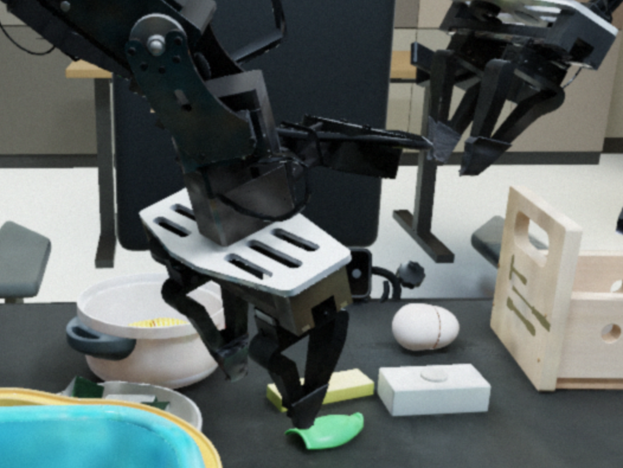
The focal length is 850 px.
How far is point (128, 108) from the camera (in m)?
1.314
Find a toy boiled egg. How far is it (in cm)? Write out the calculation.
Position in the image: (412, 333)
Opposite edges: (392, 327), (440, 327)
Apparent size = 440 - 392 = 48 px
Actual size ≈ 3.8 cm
Depth = focal length × actual size / apparent size = 850 × 3.8 / 48 = 67.3 cm
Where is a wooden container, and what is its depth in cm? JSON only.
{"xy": [566, 322], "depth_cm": 61.4}
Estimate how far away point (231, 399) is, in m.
0.617
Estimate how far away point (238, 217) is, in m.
0.437
